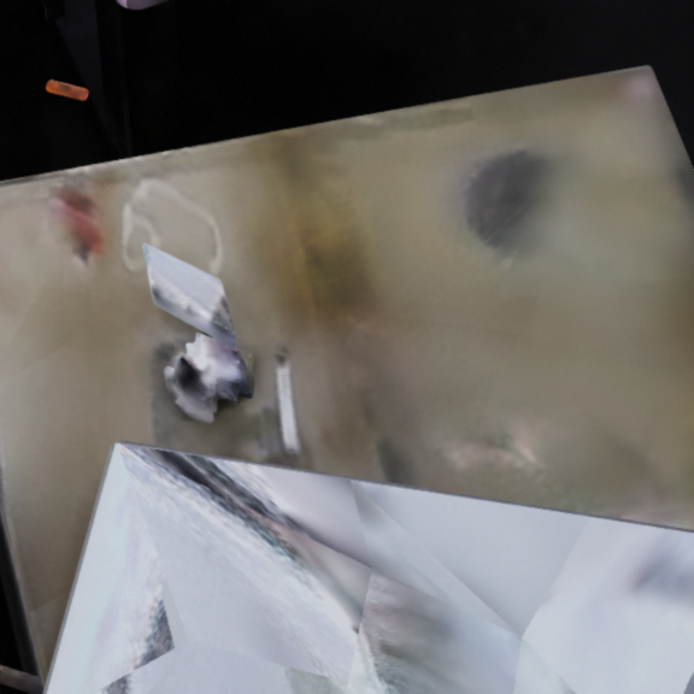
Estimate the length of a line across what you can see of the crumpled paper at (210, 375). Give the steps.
True size: about 5.3 cm
Edge pixels: (186, 354), (237, 400)
Size in the image = sqrt((237 - 186)^2 + (400 - 354)^2) = 69 px
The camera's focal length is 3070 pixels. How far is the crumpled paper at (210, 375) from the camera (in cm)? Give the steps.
Distance = focal length * true size / size in the image = 3070 * 5.3 / 69 = 235.8 cm
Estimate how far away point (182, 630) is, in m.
2.047
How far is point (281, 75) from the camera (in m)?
3.498
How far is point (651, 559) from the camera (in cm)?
204.9
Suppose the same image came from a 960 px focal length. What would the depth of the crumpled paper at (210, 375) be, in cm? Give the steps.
Distance = focal length * true size / size in the image = 960 * 5.3 / 69 = 73.7 cm
